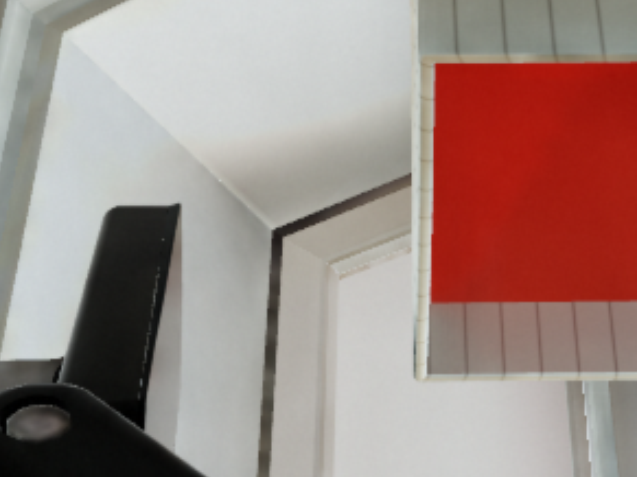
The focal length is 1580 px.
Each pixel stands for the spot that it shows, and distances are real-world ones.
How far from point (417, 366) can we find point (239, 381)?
87mm

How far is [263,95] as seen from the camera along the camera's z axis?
319 mm

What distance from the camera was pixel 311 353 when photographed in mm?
326

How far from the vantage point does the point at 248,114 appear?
324 millimetres

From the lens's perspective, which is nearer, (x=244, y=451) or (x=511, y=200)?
(x=511, y=200)

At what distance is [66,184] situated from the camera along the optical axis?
0.957 ft

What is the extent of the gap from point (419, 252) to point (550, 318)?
0.04 m

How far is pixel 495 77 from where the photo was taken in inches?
11.04

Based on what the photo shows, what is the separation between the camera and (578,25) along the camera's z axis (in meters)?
0.19

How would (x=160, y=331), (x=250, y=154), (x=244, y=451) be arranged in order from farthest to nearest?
(x=250, y=154) → (x=244, y=451) → (x=160, y=331)

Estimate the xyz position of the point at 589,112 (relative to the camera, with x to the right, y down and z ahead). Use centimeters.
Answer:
(4.8, -2.2, 27.4)

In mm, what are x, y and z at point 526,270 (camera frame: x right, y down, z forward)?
(33, 5, 253)

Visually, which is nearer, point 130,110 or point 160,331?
point 160,331

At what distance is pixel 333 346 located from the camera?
0.33 meters

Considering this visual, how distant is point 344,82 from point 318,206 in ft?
0.13

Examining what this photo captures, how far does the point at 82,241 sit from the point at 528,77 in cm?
8.6

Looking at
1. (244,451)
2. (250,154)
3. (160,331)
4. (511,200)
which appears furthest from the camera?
(250,154)

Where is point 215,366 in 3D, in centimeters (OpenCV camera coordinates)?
(-2.0, 2.5, 31.4)

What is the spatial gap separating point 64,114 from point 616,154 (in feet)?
0.34

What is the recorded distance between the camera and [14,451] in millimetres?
110

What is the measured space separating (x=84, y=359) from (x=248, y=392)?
195mm

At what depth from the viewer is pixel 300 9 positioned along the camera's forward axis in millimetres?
301
